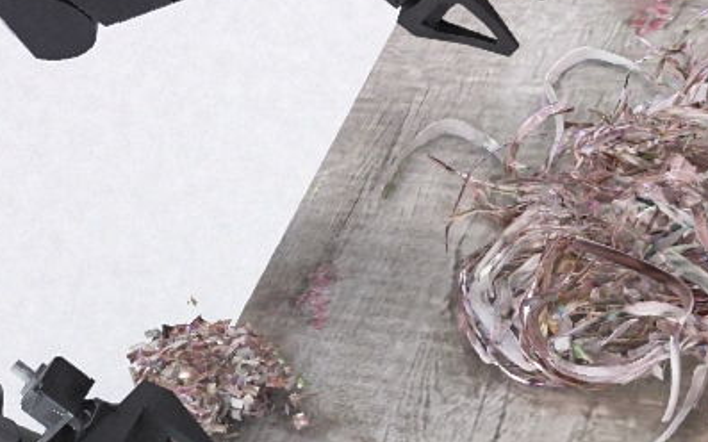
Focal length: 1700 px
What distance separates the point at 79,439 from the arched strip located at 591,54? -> ~764 millimetres
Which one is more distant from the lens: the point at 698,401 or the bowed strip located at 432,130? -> The bowed strip located at 432,130 is further away.
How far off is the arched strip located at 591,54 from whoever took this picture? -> 1513 millimetres.
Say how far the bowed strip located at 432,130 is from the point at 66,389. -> Somewhere around 687 millimetres.
